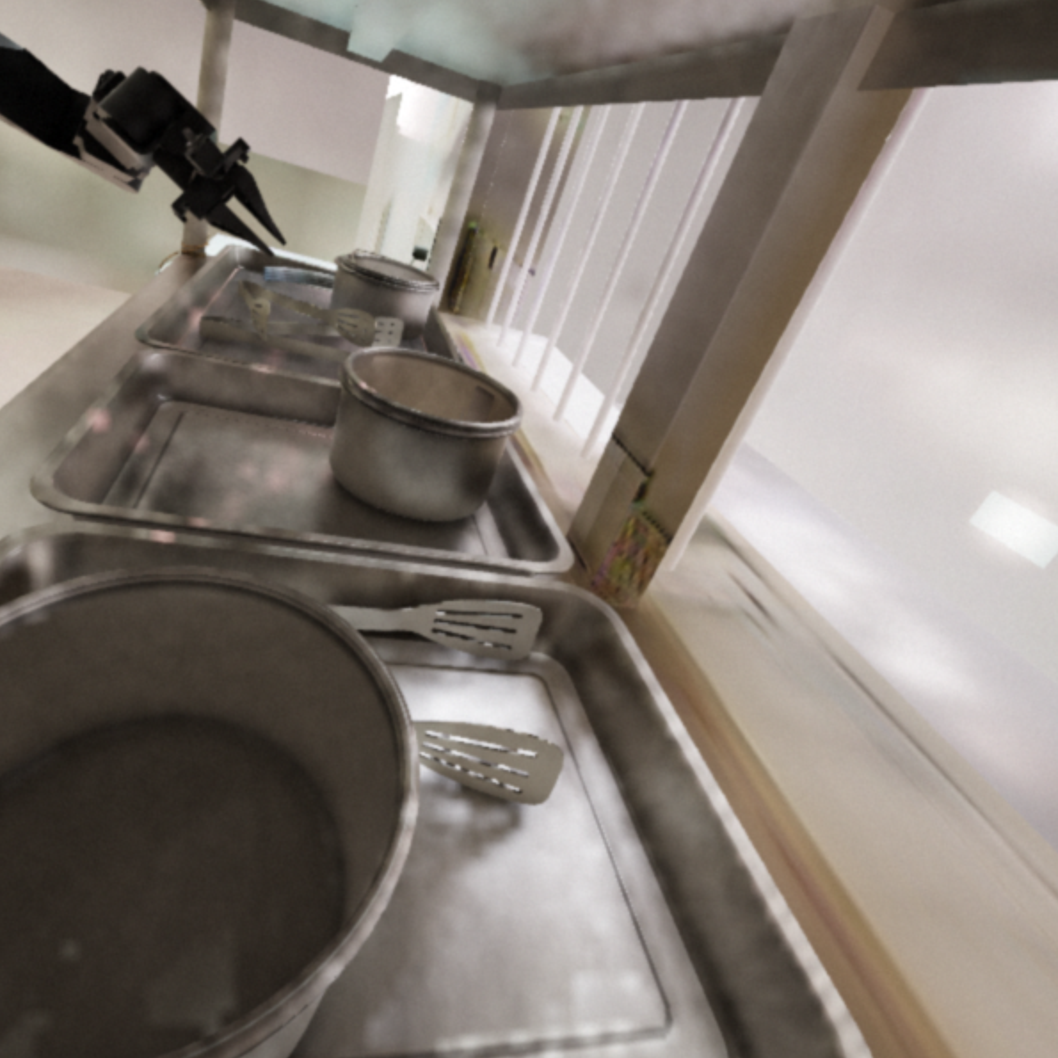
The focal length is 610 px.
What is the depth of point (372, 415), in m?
0.510
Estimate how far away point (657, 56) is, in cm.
57.2
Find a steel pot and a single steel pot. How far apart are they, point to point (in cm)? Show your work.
Steel pot: at (438, 473), depth ≈ 51.9 cm
Single steel pot: at (72, 859), depth ≈ 24.4 cm
Gap in the image plane ≈ 20.2 cm
Depth gap = 51.9 - 24.4 = 27.5 cm
Straight-line distance = sqrt(gap in the image plane^2 + depth gap^2) = sqrt(20.2^2 + 27.5^2) = 34.1 cm
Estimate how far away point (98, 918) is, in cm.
23.0
